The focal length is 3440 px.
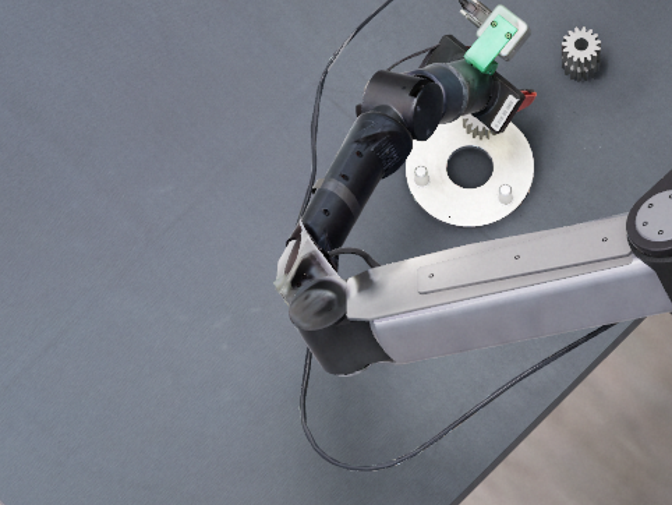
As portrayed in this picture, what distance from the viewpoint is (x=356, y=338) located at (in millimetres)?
3248

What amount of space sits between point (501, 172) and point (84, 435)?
527 mm

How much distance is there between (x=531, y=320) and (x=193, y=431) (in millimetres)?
541

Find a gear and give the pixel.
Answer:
(575, 59)

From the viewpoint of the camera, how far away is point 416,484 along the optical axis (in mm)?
3567

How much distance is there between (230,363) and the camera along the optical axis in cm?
362.9

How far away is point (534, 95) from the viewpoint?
362.4 centimetres

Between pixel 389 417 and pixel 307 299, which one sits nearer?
pixel 307 299

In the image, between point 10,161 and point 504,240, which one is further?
point 10,161

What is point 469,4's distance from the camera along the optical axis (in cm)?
355.2

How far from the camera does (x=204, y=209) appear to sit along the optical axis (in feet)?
12.12

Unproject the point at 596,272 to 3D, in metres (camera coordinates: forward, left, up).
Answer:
(3.146, -0.238, -0.019)

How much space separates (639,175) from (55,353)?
65.2 centimetres

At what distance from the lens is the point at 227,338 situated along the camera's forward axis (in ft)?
11.94

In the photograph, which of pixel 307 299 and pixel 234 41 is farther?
pixel 234 41

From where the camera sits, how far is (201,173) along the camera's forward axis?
3712 mm

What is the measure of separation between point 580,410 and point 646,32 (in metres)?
0.91

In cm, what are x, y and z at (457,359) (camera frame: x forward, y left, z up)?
(361.5, -12.8, -11.2)
